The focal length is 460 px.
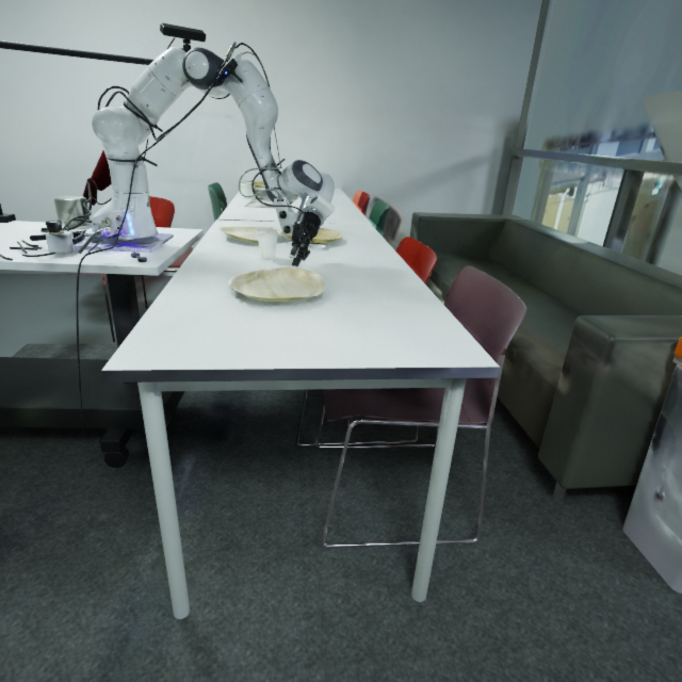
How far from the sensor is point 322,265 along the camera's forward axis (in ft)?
4.987

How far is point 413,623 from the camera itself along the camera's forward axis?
118.1cm

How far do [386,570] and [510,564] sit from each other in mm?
376

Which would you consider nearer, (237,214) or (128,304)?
(128,304)

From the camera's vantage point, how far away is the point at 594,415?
4.508 ft

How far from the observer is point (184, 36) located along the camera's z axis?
181.6 cm

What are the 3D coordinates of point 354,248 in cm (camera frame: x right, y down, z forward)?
(5.1, -35.4, 176.6)

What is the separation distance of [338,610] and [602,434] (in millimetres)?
935

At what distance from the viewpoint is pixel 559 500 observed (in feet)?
5.263

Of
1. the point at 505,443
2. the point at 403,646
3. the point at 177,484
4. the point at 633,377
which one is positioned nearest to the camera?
the point at 403,646

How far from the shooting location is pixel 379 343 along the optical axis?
978mm

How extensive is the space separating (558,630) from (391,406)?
0.709m

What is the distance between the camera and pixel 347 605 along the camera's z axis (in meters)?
1.217

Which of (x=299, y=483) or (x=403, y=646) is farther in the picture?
(x=299, y=483)

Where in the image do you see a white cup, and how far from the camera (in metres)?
(264,246), 1.529 metres

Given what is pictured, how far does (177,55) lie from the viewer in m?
1.333

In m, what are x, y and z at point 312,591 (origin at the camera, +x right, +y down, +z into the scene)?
(-0.077, 0.682, 1.249)

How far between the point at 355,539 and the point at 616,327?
0.999 metres
